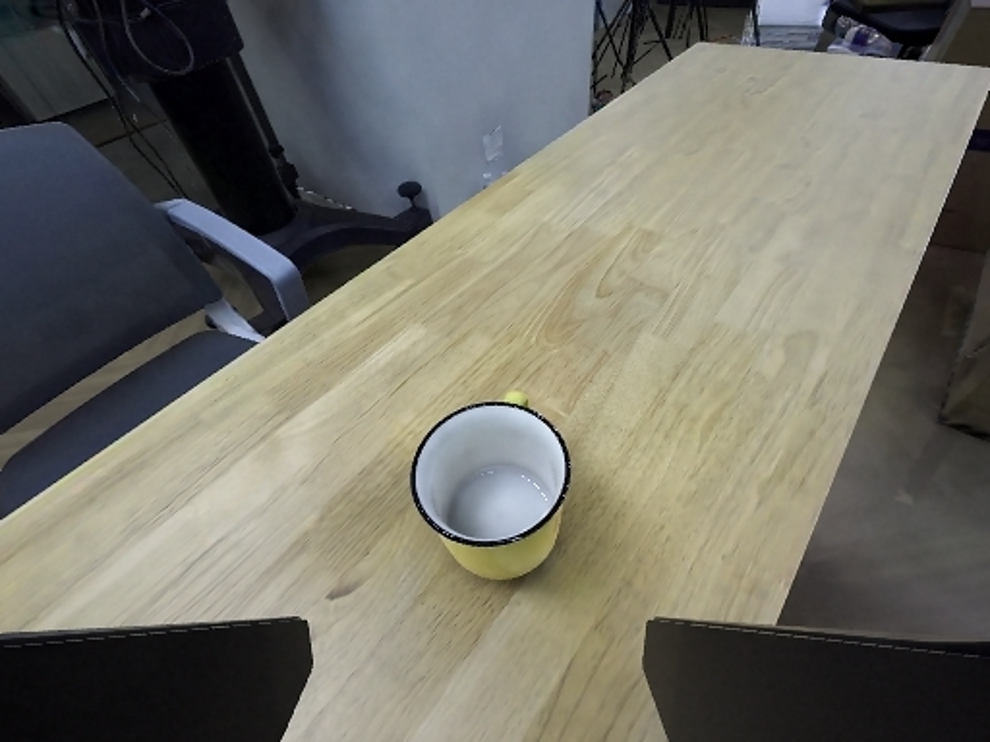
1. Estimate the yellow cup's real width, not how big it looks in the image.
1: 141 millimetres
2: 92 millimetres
2
